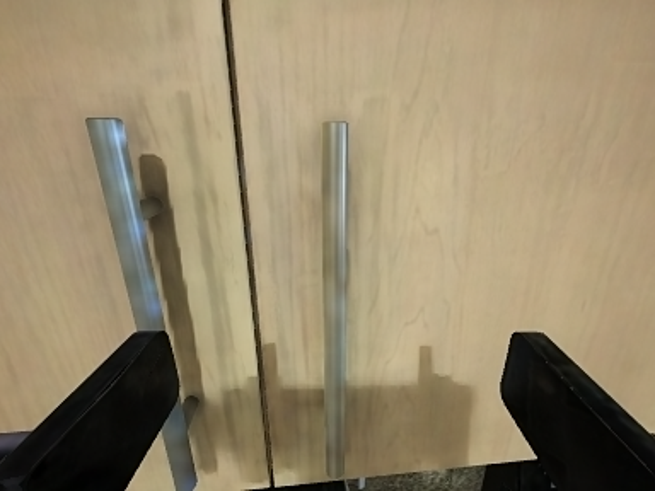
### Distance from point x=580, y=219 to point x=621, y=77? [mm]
76 mm

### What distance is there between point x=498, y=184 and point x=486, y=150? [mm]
21 mm

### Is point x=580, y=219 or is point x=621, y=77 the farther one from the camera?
point x=580, y=219

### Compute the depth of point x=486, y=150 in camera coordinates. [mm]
166 mm

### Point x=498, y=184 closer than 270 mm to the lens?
yep

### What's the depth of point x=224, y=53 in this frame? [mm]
143 mm

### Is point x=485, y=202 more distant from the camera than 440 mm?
nope

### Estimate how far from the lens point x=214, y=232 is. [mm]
169 mm

